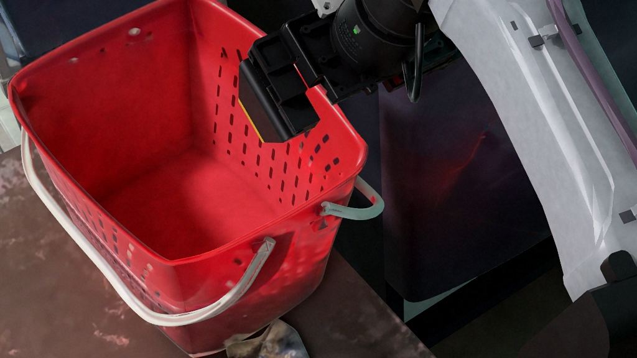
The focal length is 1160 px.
- What's the distance to the spot at pixel [544, 268] from the camera position in m? Number only.
= 1.84
- What's the distance to the spot at pixel [480, 218] from the camera position in m? Number only.
= 1.47
- What's the distance to the spot at pixel [227, 15] from the camera position in m? Number only.
= 1.08
